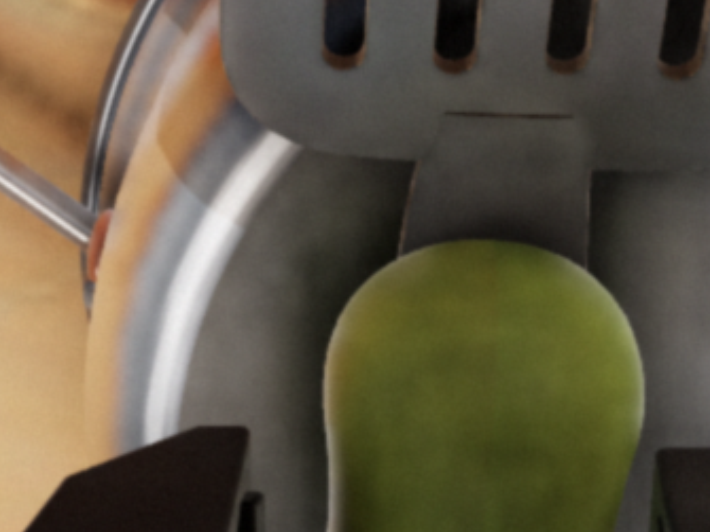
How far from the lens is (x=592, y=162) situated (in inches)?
4.36

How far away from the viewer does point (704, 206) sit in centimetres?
11.9

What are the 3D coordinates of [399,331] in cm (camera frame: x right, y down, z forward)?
(0.2, 0.4, 10.3)

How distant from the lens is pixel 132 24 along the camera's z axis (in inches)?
5.66

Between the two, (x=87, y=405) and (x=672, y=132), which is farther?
(x=87, y=405)

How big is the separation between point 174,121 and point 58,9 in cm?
2.9

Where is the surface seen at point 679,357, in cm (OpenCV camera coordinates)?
(2.1, 0.6, 12.4)

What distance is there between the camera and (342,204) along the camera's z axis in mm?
119

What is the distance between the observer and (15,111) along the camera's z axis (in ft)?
0.494

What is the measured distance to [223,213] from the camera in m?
0.119

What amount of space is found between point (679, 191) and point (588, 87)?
0.044ft

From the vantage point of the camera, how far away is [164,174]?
0.122 metres

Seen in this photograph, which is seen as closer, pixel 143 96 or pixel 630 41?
pixel 630 41

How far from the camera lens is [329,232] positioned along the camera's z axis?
0.120 m

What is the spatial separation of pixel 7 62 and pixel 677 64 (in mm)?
58

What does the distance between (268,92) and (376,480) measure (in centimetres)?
2.3

